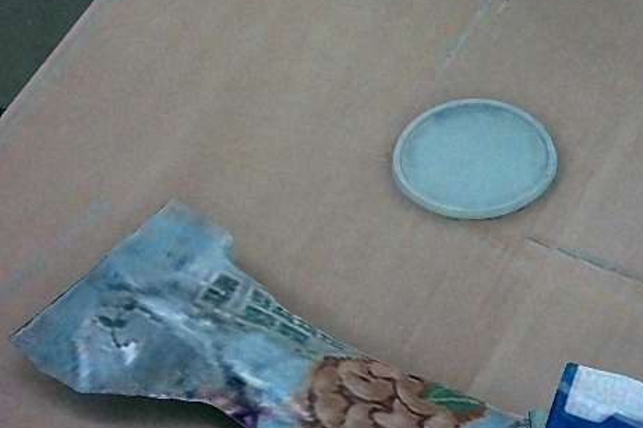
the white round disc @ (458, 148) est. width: 7 centimeters
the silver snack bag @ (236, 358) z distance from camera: 106 centimeters
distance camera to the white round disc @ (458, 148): 118 centimeters
